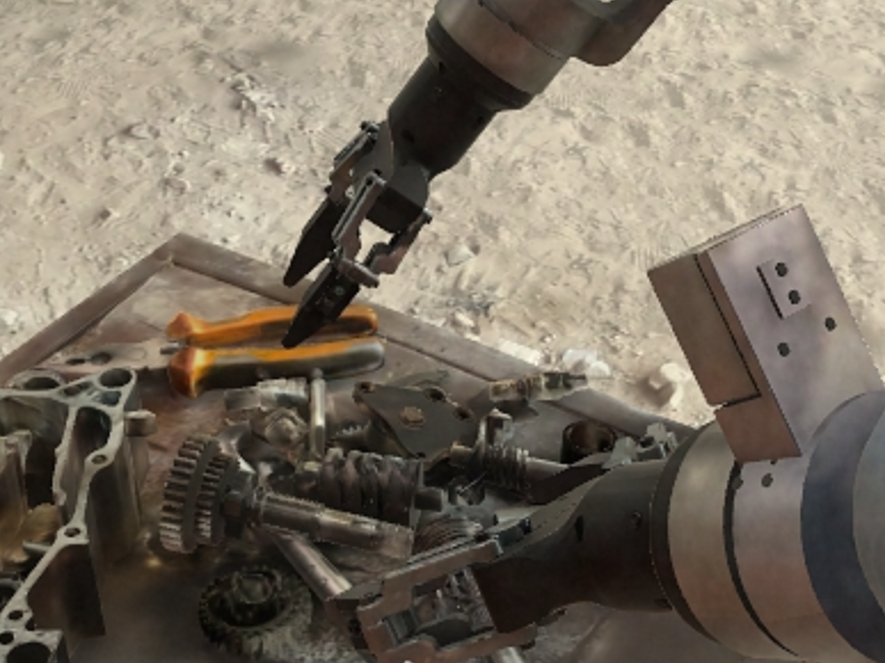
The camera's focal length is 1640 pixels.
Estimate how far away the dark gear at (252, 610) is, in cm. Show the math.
True span ≈ 5.6 cm
Edges: (199, 610), (313, 610)
Span in pixels = 313 - 199 = 114 px
Depth = focal length × true span / span in pixels = 1640 × 5.6 / 114 = 80.6 cm
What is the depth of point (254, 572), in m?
0.828
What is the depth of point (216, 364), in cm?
95.0
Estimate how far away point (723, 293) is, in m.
0.423
